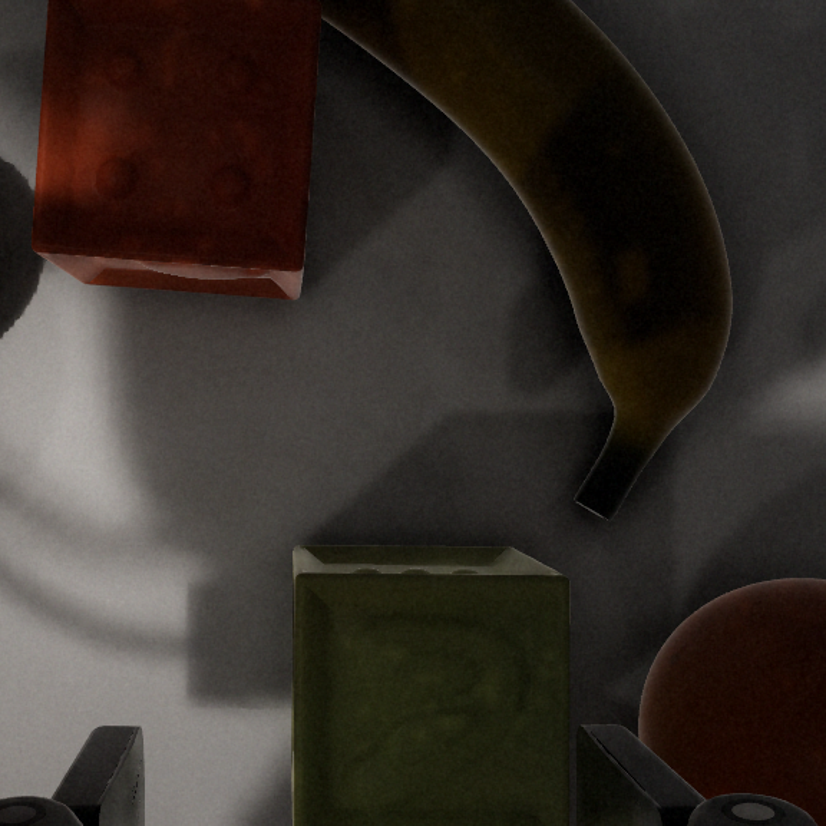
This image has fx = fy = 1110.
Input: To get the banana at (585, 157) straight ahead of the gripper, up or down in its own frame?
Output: up
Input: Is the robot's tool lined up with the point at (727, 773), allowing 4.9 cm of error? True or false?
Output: false
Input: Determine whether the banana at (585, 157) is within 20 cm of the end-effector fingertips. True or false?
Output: true
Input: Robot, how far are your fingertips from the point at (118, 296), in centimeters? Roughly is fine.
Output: approx. 15 cm
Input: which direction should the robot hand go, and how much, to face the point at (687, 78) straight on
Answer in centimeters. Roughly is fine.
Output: 9 cm right, 14 cm up
